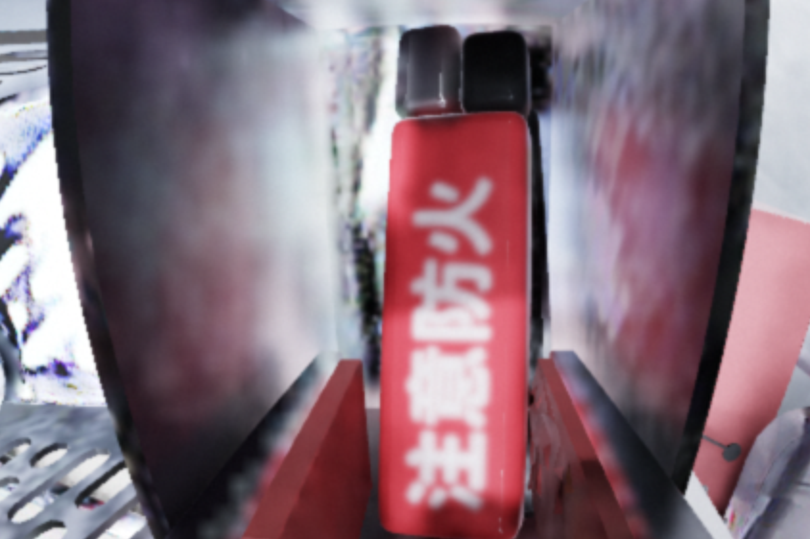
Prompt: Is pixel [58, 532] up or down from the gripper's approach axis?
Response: Down.

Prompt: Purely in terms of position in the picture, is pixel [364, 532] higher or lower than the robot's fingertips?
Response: Lower.

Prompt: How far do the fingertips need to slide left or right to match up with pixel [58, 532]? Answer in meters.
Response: Left 0.123 m.

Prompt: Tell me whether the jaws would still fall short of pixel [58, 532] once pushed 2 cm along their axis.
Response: Yep.

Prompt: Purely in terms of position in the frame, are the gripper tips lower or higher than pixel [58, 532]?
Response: Higher.

